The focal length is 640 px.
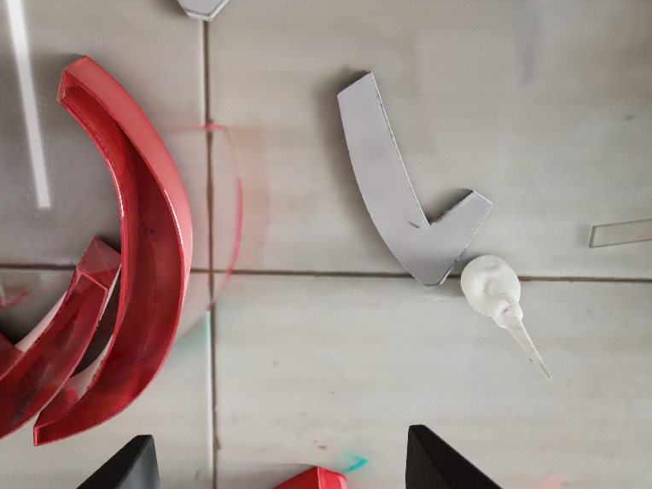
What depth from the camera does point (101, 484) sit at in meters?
0.087

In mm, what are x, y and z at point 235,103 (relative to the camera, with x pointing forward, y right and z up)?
(359, -51, 79)

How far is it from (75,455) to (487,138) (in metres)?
0.362

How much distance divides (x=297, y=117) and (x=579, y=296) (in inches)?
8.84

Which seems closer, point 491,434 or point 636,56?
point 636,56

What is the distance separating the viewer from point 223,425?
0.457 metres

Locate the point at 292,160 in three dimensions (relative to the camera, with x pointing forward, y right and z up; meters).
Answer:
(0.376, -0.020, 0.050)

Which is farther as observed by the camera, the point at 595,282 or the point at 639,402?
the point at 639,402

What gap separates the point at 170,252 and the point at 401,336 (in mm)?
165

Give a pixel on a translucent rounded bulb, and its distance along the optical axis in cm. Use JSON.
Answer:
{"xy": [489, 273], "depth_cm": 39.4}

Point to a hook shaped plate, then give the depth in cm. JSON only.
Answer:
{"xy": [373, 144], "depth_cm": 37.3}

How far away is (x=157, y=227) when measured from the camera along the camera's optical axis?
0.384 metres

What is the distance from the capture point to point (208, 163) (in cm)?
37.2

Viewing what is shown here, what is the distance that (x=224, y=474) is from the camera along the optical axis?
18.77 inches

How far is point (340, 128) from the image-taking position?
370mm

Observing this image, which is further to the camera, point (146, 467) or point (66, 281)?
point (66, 281)

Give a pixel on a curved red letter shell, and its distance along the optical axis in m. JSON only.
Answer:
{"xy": [85, 93], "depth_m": 0.339}

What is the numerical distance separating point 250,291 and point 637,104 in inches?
10.09

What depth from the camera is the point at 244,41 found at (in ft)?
1.132

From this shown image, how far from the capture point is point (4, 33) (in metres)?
0.332
